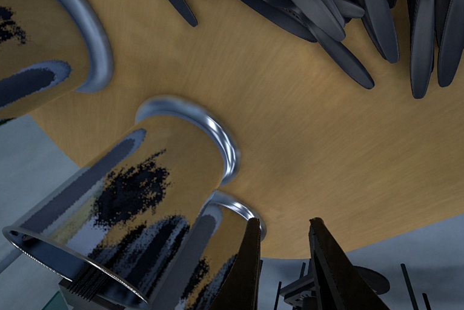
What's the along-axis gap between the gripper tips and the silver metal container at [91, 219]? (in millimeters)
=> 34 mm
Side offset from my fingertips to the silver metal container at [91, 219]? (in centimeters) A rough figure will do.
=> 13 cm left
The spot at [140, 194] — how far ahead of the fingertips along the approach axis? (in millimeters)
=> 61 mm
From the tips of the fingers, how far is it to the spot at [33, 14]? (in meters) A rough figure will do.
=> 0.27 m
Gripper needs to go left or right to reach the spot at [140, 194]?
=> Left
